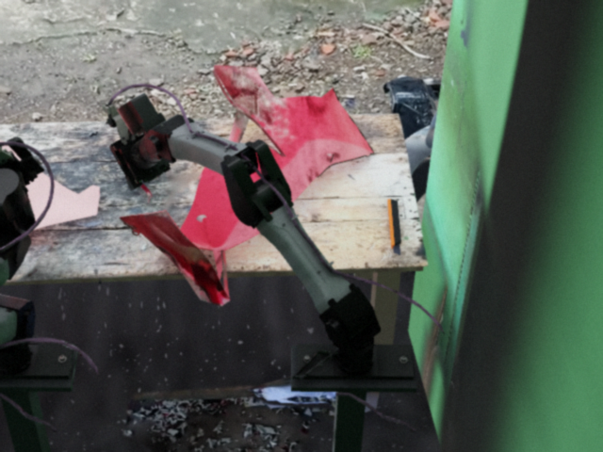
Operator: Check the photo: how much farther is the orange black flat bar at (395, 212) than pixel (241, 204)?
Robot: Just about 1 foot.
Operator: From this vantage point, how far off is the red plastic fairing at (337, 139)?
Robot: I'd estimate 8 feet.
Operator: Need depth of pixel (5, 392) from the camera.
Robot: Close to 7 feet.
Operator: Which one is farther, camera-wise: pixel (281, 119) or pixel (237, 182)?
Robot: The farther one is pixel (281, 119).
Operator: Please tell me the depth of pixel (335, 437) as seen from the camera.
Robot: It's roughly 8 feet from the lens.
Operator: Depth estimate for pixel (140, 135), please.
Robot: Its depth is about 8 feet.
Operator: For this image, determine the depth of pixel (185, 122).
Robot: Pixel (185, 122) sits about 7 feet away.
